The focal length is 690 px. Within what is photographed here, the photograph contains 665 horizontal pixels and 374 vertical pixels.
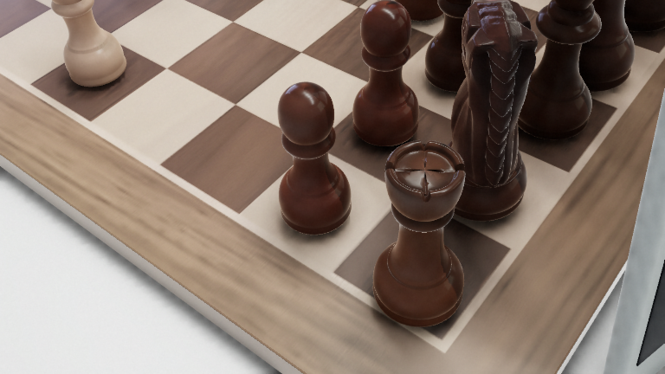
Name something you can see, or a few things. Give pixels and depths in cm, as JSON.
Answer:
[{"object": "dark brown rook", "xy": [435, 172], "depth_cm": 16.6}, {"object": "dark brown pawn", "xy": [309, 193], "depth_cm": 21.1}, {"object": "dark brown knight", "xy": [497, 88], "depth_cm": 18.1}]

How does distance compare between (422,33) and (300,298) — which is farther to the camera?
(422,33)

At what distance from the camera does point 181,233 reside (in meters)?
0.227

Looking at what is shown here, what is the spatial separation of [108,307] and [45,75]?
0.117m

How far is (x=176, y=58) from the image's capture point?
291 mm

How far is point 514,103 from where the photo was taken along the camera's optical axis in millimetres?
188

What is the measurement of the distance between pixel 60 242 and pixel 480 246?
14.5 centimetres

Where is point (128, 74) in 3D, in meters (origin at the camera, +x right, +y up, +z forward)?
(-0.084, 0.046, 0.285)

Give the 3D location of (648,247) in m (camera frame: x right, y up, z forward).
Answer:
(0.066, -0.012, 0.144)

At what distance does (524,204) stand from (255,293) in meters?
0.091

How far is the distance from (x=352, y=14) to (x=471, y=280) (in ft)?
0.479

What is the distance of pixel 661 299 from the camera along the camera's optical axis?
160 mm

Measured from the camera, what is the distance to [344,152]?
247mm

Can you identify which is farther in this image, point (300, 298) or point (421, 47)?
point (421, 47)

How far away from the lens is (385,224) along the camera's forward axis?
0.736 ft

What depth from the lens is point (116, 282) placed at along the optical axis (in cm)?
23.1

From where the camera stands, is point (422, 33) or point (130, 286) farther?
point (422, 33)

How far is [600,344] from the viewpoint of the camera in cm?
20.5
